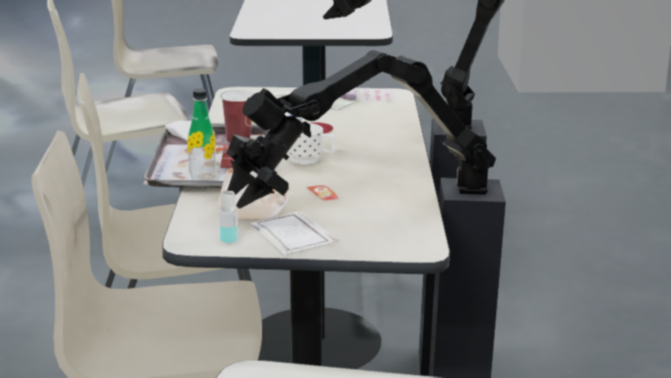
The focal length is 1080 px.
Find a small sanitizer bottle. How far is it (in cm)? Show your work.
Pixel: (229, 235)
Edges: (228, 207), (228, 242)
Span in the image = 242 - 207 = 35 px
True span ≈ 7.4 cm
Distance = focal length · true span / span in the image = 1080 · 7.4 / 35 = 228.3 cm
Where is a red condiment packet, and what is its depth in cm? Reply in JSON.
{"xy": [329, 193], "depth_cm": 246.4}
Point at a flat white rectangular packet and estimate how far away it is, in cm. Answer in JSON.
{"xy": [286, 227], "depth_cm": 229.1}
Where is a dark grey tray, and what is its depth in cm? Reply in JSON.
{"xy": [158, 150], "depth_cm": 268.2}
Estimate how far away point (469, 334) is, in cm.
259.4
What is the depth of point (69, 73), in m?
3.76
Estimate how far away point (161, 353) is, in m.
2.42
